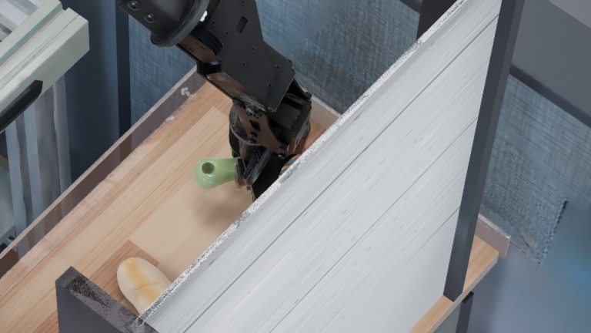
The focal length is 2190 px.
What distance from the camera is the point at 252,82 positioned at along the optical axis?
4.715ft

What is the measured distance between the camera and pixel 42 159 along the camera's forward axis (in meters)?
1.88

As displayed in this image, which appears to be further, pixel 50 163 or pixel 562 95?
pixel 50 163

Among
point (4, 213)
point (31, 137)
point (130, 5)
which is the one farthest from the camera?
point (4, 213)

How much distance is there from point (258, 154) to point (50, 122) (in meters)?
0.40

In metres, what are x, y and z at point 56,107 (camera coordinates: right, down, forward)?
(-0.201, -0.050, 1.846)

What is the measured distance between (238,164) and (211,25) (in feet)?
0.57

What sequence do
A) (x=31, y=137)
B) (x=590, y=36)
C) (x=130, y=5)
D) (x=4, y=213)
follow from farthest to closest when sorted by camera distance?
(x=4, y=213)
(x=31, y=137)
(x=590, y=36)
(x=130, y=5)

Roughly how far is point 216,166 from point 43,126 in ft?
0.94

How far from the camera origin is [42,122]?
6.034ft

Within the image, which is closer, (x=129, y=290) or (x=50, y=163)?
(x=129, y=290)

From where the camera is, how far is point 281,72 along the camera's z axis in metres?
1.45

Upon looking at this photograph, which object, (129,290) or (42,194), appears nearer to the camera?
(129,290)

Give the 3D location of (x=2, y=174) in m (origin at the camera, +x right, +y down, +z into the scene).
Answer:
(-0.272, 0.008, 2.037)

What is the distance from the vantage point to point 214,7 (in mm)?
1427

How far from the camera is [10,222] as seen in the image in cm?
200.9

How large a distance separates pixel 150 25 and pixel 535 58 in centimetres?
27.0

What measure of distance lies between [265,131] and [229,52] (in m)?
0.07

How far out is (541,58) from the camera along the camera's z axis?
4.920 feet

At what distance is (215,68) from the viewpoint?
4.745 ft

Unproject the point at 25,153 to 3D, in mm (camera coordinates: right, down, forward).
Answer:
(-236, -12, 1908)

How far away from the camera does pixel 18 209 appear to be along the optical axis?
197.6 centimetres

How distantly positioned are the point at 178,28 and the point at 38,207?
57.1 centimetres
